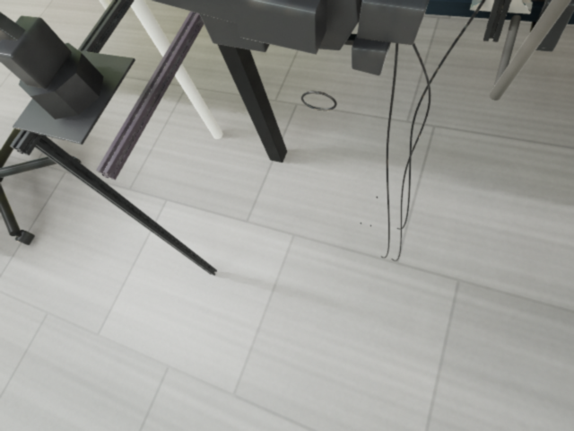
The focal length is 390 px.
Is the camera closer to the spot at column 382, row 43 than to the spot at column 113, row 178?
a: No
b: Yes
b
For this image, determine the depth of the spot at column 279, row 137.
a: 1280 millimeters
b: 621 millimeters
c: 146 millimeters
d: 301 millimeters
a
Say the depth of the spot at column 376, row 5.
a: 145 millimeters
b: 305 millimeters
b
